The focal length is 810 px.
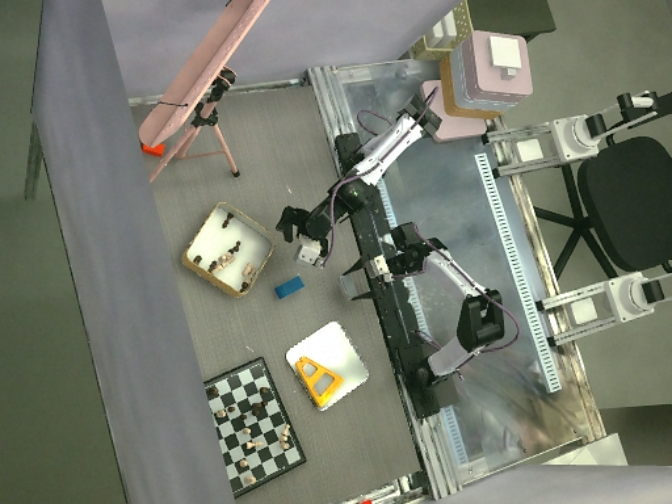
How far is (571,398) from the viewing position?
2.379m

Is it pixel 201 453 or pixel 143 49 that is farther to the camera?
pixel 143 49

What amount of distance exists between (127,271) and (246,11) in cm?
67.0

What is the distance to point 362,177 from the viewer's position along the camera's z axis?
1842mm

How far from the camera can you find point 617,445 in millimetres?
2403

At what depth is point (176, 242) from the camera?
6.672 feet

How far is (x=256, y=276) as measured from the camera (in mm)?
2032

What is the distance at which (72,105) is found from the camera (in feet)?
4.887

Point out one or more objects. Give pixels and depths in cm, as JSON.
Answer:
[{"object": "white square block", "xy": [508, 47], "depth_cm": 228.6}, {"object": "square tin lid", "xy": [334, 356], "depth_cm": 212.2}, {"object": "pink music stand", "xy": [227, 22], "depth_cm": 169.9}, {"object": "gold tin box", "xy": [248, 234], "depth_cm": 210.4}]

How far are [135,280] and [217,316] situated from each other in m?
0.734

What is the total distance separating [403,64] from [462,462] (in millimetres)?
1159

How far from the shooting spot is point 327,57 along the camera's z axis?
2251 millimetres

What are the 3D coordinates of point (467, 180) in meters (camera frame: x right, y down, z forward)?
(0.393, -0.213, 2.413)

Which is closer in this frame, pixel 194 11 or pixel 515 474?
pixel 194 11

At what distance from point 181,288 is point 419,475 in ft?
2.632

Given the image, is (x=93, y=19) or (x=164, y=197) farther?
(x=164, y=197)

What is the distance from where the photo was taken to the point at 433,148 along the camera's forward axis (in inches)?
94.14

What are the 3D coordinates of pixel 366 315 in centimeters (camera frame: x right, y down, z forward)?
(8.3, 17.2, 218.8)
